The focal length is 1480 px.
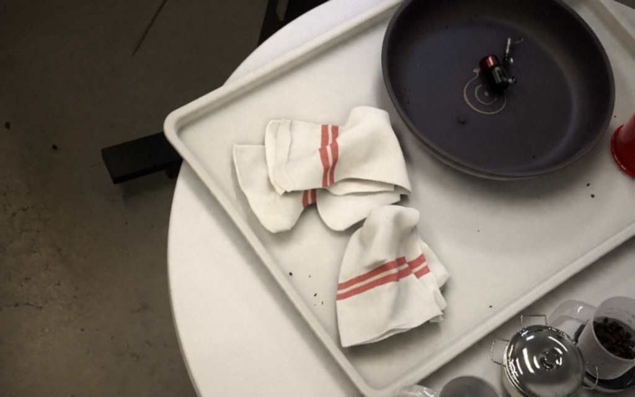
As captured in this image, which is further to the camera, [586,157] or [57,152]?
[57,152]

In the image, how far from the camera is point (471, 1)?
201.6cm

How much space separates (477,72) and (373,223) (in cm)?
32.2

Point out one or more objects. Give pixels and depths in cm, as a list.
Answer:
- striped towel (371, 282): 176.3 cm
- shiny metal container (506, 359): 174.9 cm
- pot lid (547, 373): 173.8 cm

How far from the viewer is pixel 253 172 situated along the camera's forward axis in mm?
1843

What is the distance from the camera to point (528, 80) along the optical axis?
1.99 meters

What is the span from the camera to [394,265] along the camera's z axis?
1759 millimetres

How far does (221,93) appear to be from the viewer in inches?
73.69

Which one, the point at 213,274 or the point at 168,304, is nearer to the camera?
the point at 213,274

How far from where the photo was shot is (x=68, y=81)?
2732 mm

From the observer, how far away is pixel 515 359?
1.75m

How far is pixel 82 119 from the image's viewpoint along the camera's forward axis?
2700 mm

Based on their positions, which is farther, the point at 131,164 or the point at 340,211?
the point at 131,164

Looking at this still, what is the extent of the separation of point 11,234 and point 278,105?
83.9 cm

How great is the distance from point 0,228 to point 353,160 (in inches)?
37.27

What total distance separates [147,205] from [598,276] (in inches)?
39.91

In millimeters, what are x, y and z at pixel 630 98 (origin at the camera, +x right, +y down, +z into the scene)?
(425, -136, 2010)

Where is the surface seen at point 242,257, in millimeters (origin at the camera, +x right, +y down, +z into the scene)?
(-91, 71, 1800)
